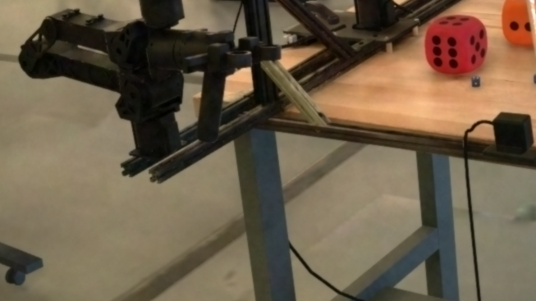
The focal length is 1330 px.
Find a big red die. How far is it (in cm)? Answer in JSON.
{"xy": [468, 38], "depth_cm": 218.3}
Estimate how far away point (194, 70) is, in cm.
182.7
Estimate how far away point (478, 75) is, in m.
2.205
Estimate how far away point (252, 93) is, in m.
2.200
